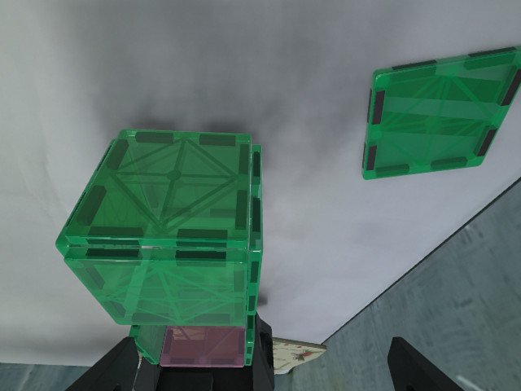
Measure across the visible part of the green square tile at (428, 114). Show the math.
Actual span ~ 7.5 cm
Opposite edges: (367, 122), (511, 104)
Span in the image = sqrt((511 - 367)**2 + (122 - 104)**2) = 145 px
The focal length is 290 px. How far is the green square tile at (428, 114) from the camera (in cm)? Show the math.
Distance = focal length * actual span / span in the image = 290 * 7.5 / 145 = 15.0 cm
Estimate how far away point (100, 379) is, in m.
0.089
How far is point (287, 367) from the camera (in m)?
0.564
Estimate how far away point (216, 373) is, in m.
0.314
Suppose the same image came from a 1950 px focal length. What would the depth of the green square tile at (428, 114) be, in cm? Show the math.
Distance = focal length * actual span / span in the image = 1950 * 7.5 / 145 = 100.9 cm
